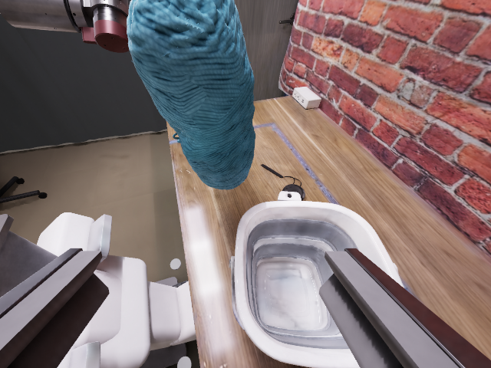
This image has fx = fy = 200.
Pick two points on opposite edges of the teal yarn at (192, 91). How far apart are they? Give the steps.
True size ≈ 10.1 cm
Endpoints: (153, 101), (253, 77)
Size in the image = √((253 - 153)² + (101 - 77)²) = 103 px
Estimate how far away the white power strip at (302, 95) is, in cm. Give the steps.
True size ≈ 15.6 cm
Endpoints: (293, 88), (317, 107)
Size in the image = √((317 - 293)² + (107 - 88)²) = 31 px
Depth = focal length · true size / size in the image = 200 · 15.6 / 31 = 100.6 cm
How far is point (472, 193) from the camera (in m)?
0.515
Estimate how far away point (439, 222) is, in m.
0.563
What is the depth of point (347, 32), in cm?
75.6
